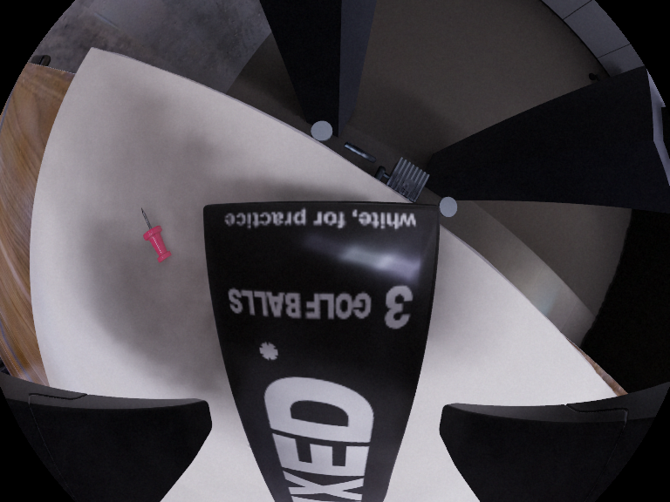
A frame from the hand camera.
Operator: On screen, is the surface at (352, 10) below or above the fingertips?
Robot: above
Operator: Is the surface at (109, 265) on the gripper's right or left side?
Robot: left
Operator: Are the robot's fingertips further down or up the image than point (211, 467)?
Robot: up
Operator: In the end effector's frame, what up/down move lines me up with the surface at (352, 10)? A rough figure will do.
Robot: up 41 cm
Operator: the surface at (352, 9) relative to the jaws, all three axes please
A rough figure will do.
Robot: right 3 cm / up 41 cm / forward 14 cm
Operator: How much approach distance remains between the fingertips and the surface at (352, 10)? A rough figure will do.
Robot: 14 cm
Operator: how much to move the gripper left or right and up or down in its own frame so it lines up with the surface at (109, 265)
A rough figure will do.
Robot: left 10 cm / up 4 cm
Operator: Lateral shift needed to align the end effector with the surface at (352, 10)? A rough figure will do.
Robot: right 3 cm
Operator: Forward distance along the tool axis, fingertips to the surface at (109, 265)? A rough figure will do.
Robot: 2 cm
